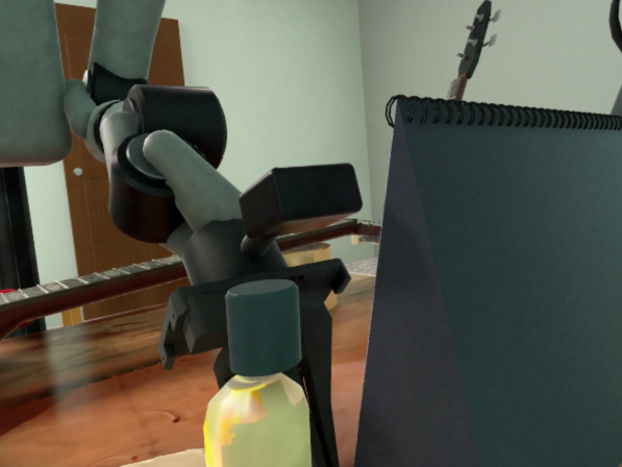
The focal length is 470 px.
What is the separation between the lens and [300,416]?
0.470ft

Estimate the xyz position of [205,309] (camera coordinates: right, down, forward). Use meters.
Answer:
(-0.050, 0.036, 0.225)

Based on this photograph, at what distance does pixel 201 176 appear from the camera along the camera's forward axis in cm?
27.6

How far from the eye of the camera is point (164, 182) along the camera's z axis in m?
0.28

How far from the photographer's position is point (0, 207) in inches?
23.56

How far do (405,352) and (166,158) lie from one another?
17.3 centimetres

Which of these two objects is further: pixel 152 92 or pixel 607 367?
pixel 152 92

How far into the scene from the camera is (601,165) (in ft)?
0.97

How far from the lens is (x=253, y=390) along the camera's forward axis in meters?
0.14

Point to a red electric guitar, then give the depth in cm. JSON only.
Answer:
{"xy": [105, 284], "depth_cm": 43.0}

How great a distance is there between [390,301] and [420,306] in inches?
0.60

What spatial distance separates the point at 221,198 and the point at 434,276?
0.473 ft

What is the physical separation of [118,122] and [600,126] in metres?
0.32

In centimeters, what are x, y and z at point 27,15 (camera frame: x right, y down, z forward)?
(-29.6, -22.8, 49.8)

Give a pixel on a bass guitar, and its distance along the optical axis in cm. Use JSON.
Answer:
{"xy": [472, 45], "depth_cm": 109.1}

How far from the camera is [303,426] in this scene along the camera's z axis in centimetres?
14.4

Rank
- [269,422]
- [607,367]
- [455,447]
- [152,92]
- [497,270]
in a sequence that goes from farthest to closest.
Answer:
[152,92]
[607,367]
[497,270]
[455,447]
[269,422]

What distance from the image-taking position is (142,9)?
54.4 cm
